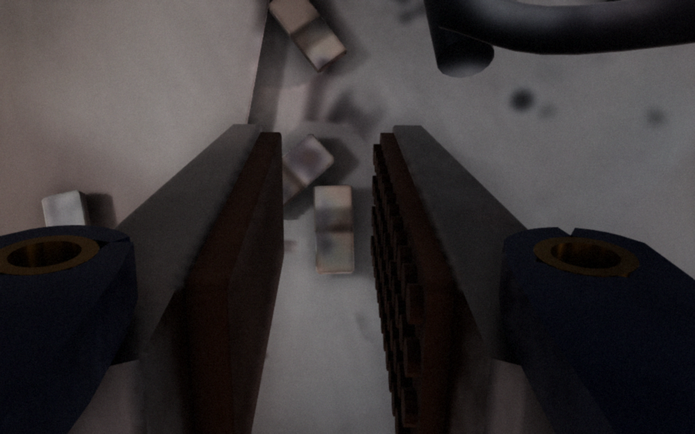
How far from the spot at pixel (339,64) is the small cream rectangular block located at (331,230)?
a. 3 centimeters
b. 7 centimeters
a
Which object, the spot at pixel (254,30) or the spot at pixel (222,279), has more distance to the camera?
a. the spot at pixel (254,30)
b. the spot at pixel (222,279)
a
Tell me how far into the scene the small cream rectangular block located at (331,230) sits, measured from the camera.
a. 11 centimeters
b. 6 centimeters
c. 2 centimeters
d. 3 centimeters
a
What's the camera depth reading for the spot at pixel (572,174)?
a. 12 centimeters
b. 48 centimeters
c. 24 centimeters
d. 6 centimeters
a
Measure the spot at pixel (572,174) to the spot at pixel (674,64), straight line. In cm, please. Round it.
3 centimeters
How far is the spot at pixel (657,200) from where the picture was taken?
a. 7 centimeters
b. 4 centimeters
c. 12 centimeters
c
